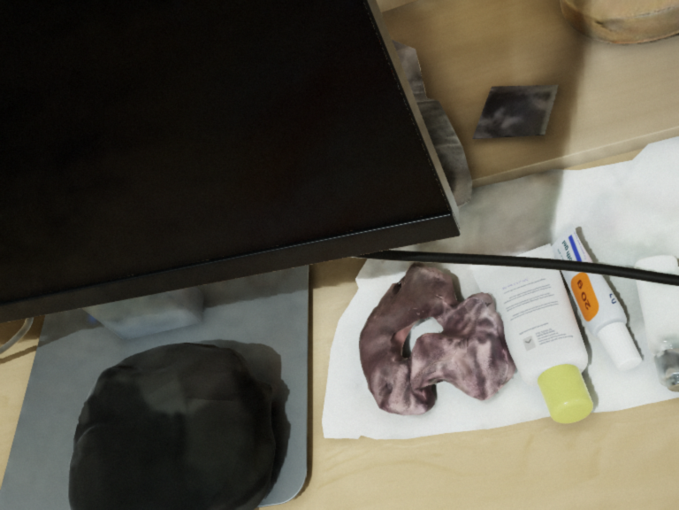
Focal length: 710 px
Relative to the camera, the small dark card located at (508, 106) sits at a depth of twenty-one inches.
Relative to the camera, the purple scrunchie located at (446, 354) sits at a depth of seventeen inches.
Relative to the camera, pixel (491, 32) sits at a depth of twenty-four inches.
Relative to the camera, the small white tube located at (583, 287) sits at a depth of seventeen inches.
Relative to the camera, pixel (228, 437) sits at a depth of sixteen inches.
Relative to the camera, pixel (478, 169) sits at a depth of twenty inches.
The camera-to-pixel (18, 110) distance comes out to ten inches.
